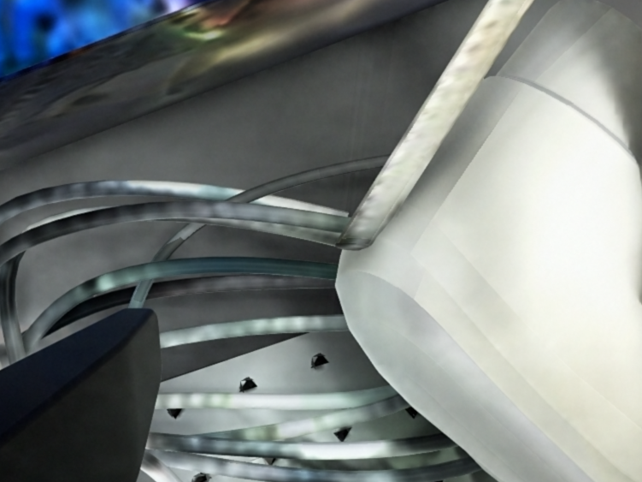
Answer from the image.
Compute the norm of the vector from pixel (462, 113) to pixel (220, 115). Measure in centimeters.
12 cm.
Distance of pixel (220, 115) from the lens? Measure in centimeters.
29 cm.
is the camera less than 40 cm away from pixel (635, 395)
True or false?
True.
